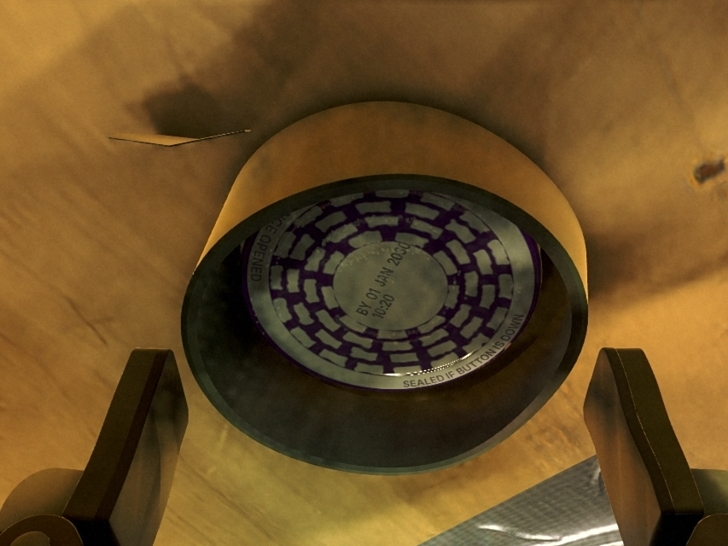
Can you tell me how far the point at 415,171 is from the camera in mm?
121

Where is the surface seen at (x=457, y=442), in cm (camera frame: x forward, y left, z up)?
(17.1, -2.2, -4.0)

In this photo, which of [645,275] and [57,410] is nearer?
[645,275]

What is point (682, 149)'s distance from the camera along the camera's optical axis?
0.471ft

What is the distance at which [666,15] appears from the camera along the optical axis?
12.7 centimetres

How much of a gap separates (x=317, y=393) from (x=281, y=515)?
65 mm

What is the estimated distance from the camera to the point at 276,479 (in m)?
0.21

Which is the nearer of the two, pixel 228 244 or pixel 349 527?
pixel 228 244

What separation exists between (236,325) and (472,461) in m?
0.09

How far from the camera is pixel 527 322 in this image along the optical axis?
0.532 ft

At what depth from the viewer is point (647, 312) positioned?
0.560 ft

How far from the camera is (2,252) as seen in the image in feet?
0.54

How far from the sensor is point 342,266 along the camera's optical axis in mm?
156

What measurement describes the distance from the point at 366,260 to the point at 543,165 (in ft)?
0.14

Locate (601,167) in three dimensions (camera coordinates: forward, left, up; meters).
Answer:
(0.147, -0.049, 0.022)

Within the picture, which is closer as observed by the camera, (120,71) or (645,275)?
(120,71)

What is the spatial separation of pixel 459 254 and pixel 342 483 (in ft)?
0.31
